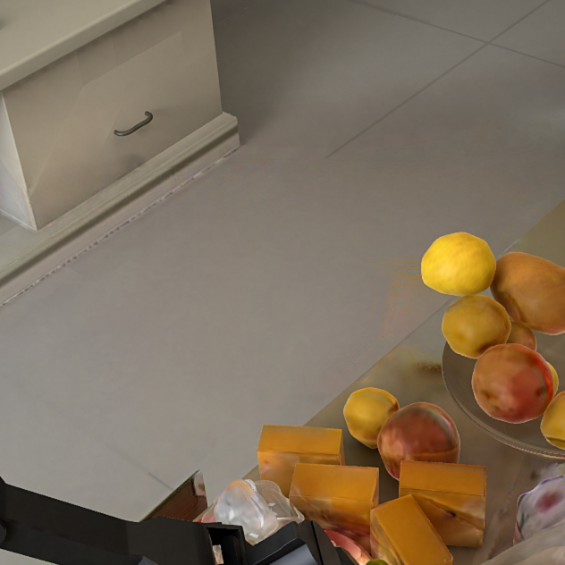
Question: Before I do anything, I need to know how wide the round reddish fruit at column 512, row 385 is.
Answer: About 0.09 m across.

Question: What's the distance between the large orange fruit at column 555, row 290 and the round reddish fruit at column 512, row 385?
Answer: Estimated: 0.15 m.

